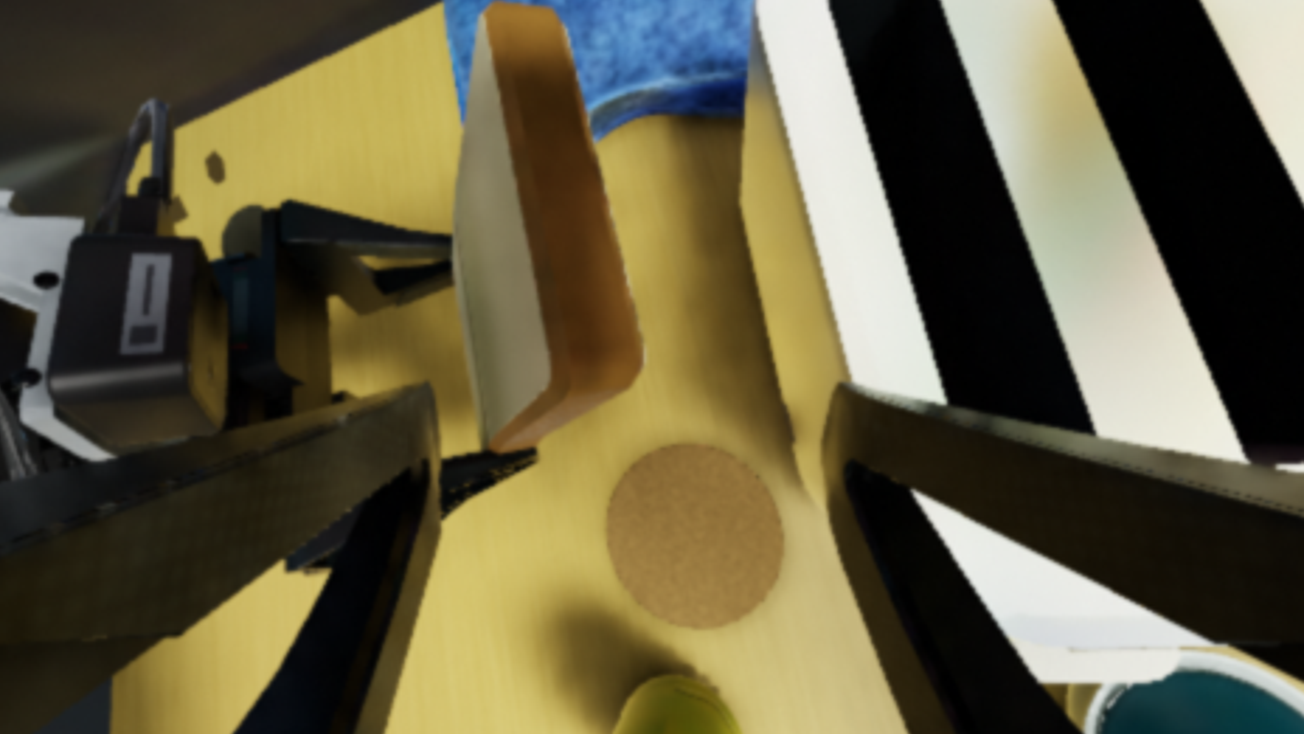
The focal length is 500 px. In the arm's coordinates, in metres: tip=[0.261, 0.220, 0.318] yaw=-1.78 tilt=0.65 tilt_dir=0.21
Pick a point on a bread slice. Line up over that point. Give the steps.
Bread slice: pixel (524, 274)
Going straight down, the gripper lands at: (716, 422)
Offset right in the image: about -0.026 m
Offset up in the image: about 0.031 m
Image right, in the arm's axes = (cos(yaw), sin(yaw)) = (cos(-1.78), sin(-1.78)) = (-0.208, -0.978)
Image up, in the arm's axes = (-sin(yaw), cos(yaw)) = (0.978, -0.208)
Move = offset right * image right + offset up * image up = -0.026 * (-0.208, -0.978) + 0.031 * (0.978, -0.208) = (0.036, 0.019) m
New position = tip + move = (0.261, 0.220) + (0.036, 0.019) = (0.297, 0.239) m
Length of the move = sqrt(0.036^2 + 0.019^2) = 0.041 m
Already lined up (within 0.02 m)? 0.041 >= 0.02, so no
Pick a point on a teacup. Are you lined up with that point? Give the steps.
Teacup: pixel (1252, 676)
Going straight down, the gripper lands at: (716, 422)
Offset right in the image: about 0.191 m
Offset up in the image: about -0.092 m
Image right, in the arm's axes = (cos(yaw), sin(yaw)) = (cos(-1.78), sin(-1.78)) = (-0.208, -0.978)
Image up, in the arm's axes = (-sin(yaw), cos(yaw)) = (0.978, -0.208)
Move = offset right * image right + offset up * image up = 0.191 * (-0.208, -0.978) + (-0.092) * (0.978, -0.208) = (-0.130, -0.168) m
New position = tip + move = (0.261, 0.220) + (-0.130, -0.168) = (0.131, 0.052) m
Length of the move = sqrt((-0.130)^2 + (-0.168)^2) = 0.212 m
Lined up (within 0.02 m)? 0.212 >= 0.02, so no
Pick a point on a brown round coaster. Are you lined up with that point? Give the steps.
Brown round coaster: pixel (698, 538)
Going straight down, the gripper lands at: (716, 422)
Offset right in the image: about -0.013 m
Offset up in the image: about -0.065 m
Image right, in the arm's axes = (cos(yaw), sin(yaw)) = (cos(-1.78), sin(-1.78)) = (-0.208, -0.978)
Image up, in the arm's axes = (-sin(yaw), cos(yaw)) = (0.978, -0.208)
Move = offset right * image right + offset up * image up = -0.013 * (-0.208, -0.978) + (-0.065) * (0.978, -0.208) = (-0.061, 0.026) m
New position = tip + move = (0.261, 0.220) + (-0.061, 0.026) = (0.200, 0.246) m
Length of the move = sqrt((-0.061)^2 + 0.026^2) = 0.066 m
Lined up (within 0.02 m)? 0.066 >= 0.02, so no
